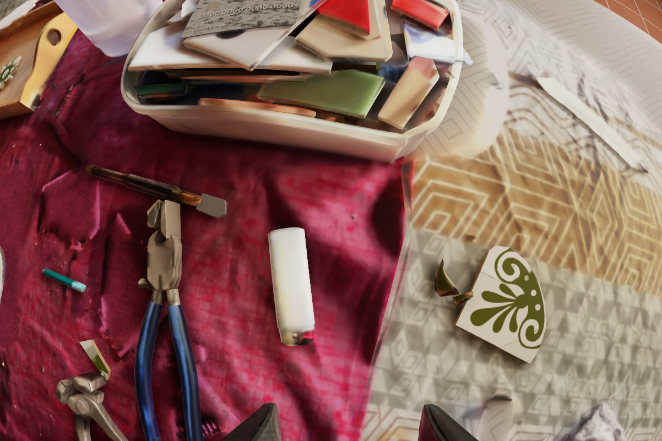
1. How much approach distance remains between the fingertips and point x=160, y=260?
13.4 cm
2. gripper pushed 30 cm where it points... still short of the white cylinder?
no
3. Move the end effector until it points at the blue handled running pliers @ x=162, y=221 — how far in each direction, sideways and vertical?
12.9 cm left, then 3.4 cm up
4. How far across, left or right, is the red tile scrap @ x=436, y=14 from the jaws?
6.8 cm right
